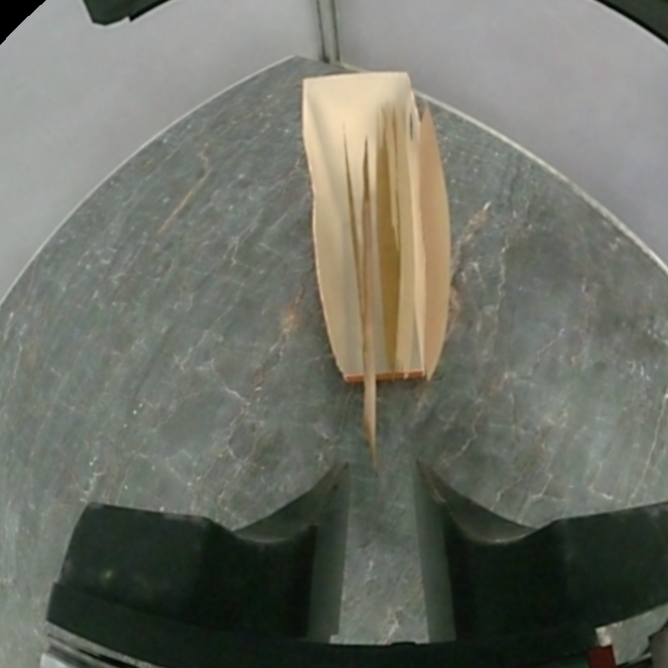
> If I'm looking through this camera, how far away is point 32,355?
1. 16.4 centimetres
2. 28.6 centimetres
2
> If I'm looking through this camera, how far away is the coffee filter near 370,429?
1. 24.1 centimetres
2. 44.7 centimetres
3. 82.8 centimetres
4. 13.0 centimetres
4
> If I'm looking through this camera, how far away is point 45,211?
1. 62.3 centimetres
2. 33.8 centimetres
2
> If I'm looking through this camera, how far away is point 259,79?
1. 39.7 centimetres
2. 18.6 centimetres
1
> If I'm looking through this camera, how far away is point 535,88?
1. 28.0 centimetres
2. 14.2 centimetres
1
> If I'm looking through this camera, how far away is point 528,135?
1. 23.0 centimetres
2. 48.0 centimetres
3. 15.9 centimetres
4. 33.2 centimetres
4
